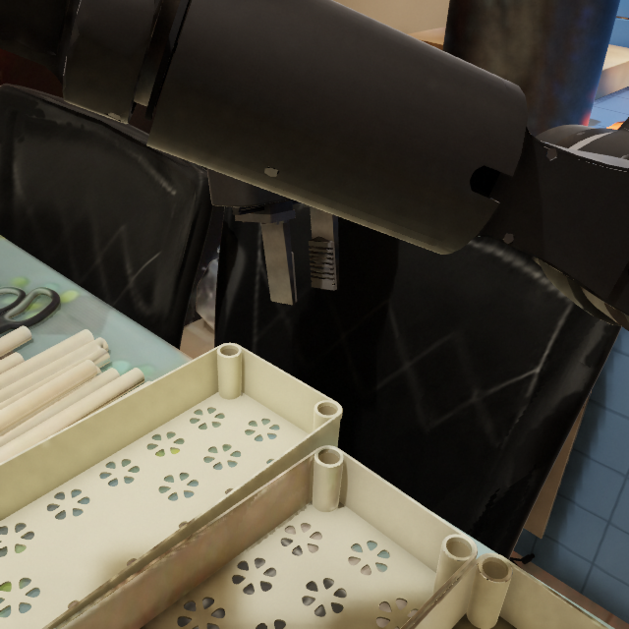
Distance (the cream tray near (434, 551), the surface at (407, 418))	21cm
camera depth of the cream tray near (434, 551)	47cm
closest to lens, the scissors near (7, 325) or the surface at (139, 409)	The surface at (139, 409)
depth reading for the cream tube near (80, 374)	60cm
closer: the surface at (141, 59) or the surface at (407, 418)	The surface at (141, 59)
